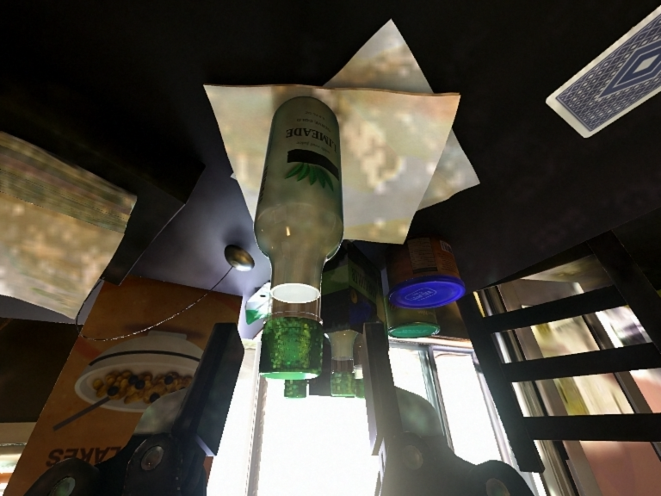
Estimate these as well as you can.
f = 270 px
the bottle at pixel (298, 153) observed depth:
14.1 centimetres
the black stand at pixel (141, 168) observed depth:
19.3 centimetres
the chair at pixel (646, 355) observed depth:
56.6 centimetres
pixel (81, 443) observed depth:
29.8 centimetres
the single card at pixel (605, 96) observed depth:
18.6 centimetres
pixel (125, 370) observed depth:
34.6 centimetres
